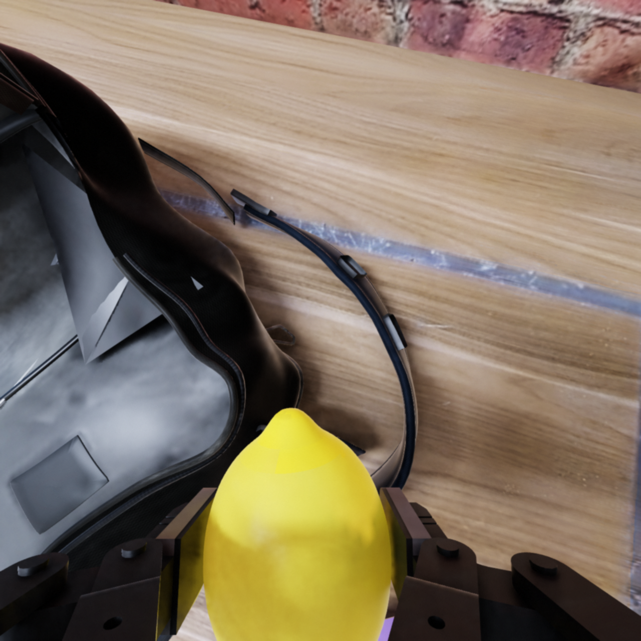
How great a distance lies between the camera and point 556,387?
0.292 metres

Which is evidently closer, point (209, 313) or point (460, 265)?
point (209, 313)

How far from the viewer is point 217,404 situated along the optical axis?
22.5cm

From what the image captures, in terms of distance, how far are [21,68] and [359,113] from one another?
29.6 centimetres

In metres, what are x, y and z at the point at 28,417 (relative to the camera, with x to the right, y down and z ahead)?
(-0.202, 0.067, 0.222)

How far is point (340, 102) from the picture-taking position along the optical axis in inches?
14.63

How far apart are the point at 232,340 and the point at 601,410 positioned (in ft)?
1.064

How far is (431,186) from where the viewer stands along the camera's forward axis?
0.343 metres

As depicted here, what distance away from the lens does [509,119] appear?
359mm

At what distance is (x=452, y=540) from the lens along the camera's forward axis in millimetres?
79

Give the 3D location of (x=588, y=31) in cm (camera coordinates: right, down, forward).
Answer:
(28.6, -30.8, 34.2)

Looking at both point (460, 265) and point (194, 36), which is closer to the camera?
point (460, 265)

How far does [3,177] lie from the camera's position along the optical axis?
11.92 inches

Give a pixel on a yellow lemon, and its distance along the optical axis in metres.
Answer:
(308,565), 0.078 metres

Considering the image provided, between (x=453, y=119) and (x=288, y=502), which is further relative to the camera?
(x=453, y=119)

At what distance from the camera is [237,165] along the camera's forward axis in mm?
357

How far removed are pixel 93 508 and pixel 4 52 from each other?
0.961 ft

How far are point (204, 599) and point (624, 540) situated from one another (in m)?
0.347
